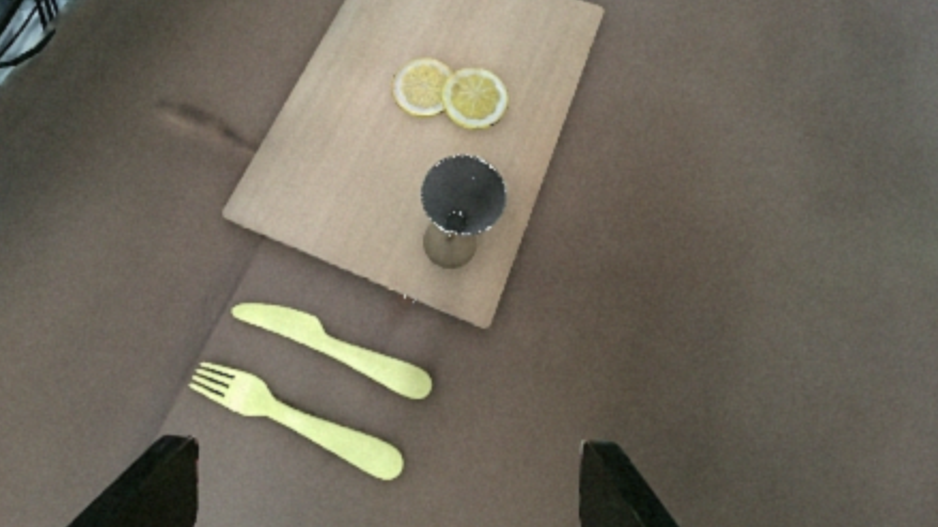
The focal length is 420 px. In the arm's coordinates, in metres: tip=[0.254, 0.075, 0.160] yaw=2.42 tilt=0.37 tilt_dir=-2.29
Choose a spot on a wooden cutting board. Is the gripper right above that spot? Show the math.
Wooden cutting board: at (355, 158)
Spot straight below the gripper: (414, 377)
Error right in the picture ≈ -0.052 m
Error up in the picture ≈ 0.178 m
Picture right, in the arm's axes = (cos(yaw), sin(yaw)) = (cos(2.42), sin(2.42)) = (-0.751, 0.661)
Picture up, in the arm's axes = (-sin(yaw), cos(yaw)) = (-0.661, -0.751)
Move = error right * picture right + error up * picture up = -0.052 * (-0.751, 0.661) + 0.178 * (-0.661, -0.751) = (-0.079, -0.168) m
Goal = tip + move = (0.254, 0.075) + (-0.079, -0.168) = (0.175, -0.093) m
Length of the move = sqrt((-0.079)^2 + (-0.168)^2) = 0.186 m
Lined up (within 0.02 m)? 0.186 >= 0.02, so no
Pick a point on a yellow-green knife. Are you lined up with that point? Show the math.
Yellow-green knife: at (347, 353)
Spot straight below the gripper: (414, 377)
Error right in the picture ≈ -0.052 m
Error up in the picture ≈ 0.017 m
Picture right, in the arm's axes = (cos(yaw), sin(yaw)) = (cos(2.42), sin(2.42)) = (-0.751, 0.661)
Picture up, in the arm's axes = (-sin(yaw), cos(yaw)) = (-0.661, -0.751)
Move = error right * picture right + error up * picture up = -0.052 * (-0.751, 0.661) + 0.017 * (-0.661, -0.751) = (0.028, -0.047) m
Goal = tip + move = (0.254, 0.075) + (0.028, -0.047) = (0.282, 0.028) m
Length of the move = sqrt(0.028^2 + (-0.047)^2) = 0.055 m
Lined up (within 0.02 m)? 0.055 >= 0.02, so no
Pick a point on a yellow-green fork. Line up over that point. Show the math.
Yellow-green fork: at (257, 397)
Spot straight below the gripper: (414, 377)
Error right in the picture ≈ -0.118 m
Error up in the picture ≈ -0.016 m
Picture right, in the arm's axes = (cos(yaw), sin(yaw)) = (cos(2.42), sin(2.42)) = (-0.751, 0.661)
Picture up, in the arm's axes = (-sin(yaw), cos(yaw)) = (-0.661, -0.751)
Move = error right * picture right + error up * picture up = -0.118 * (-0.751, 0.661) + (-0.016) * (-0.661, -0.751) = (0.099, -0.066) m
Goal = tip + move = (0.254, 0.075) + (0.099, -0.066) = (0.353, 0.009) m
Length of the move = sqrt(0.099^2 + (-0.066)^2) = 0.119 m
Lined up already (within 0.02 m)? 0.119 >= 0.02, so no
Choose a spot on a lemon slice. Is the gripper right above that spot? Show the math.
Lemon slice: at (417, 86)
Spot straight below the gripper: (414, 377)
Error right in the picture ≈ 0.002 m
Error up in the picture ≈ 0.248 m
Picture right, in the arm's axes = (cos(yaw), sin(yaw)) = (cos(2.42), sin(2.42)) = (-0.751, 0.661)
Picture up, in the arm's axes = (-sin(yaw), cos(yaw)) = (-0.661, -0.751)
Move = error right * picture right + error up * picture up = 0.002 * (-0.751, 0.661) + 0.248 * (-0.661, -0.751) = (-0.165, -0.185) m
Goal = tip + move = (0.254, 0.075) + (-0.165, -0.185) = (0.089, -0.110) m
Length of the move = sqrt((-0.165)^2 + (-0.185)^2) = 0.248 m
Lined up (within 0.02 m)? 0.248 >= 0.02, so no
